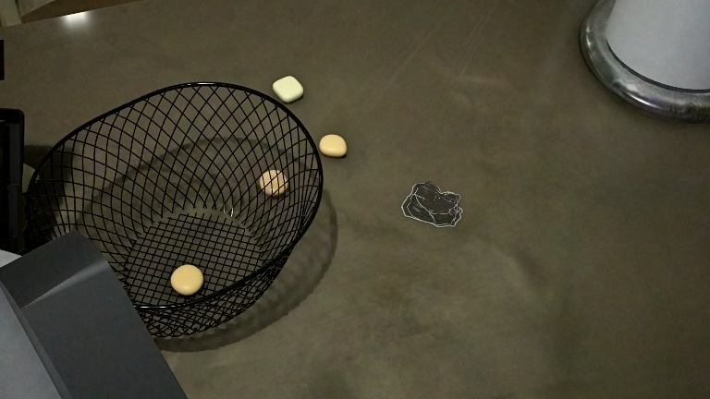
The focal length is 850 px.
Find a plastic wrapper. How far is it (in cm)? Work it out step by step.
Pixel: (432, 209)
Edge pixels: (409, 194), (459, 218)
Size in pixels = √((459 − 409)² + (218 − 194)²) = 55 px
True size ≈ 4.7 cm
Distance = focal length × true size / size in pixels = 850 × 4.7 / 55 = 72.6 cm
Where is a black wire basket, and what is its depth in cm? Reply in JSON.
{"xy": [258, 272], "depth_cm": 53.6}
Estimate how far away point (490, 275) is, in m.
0.679
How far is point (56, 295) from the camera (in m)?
0.229
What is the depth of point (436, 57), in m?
0.826
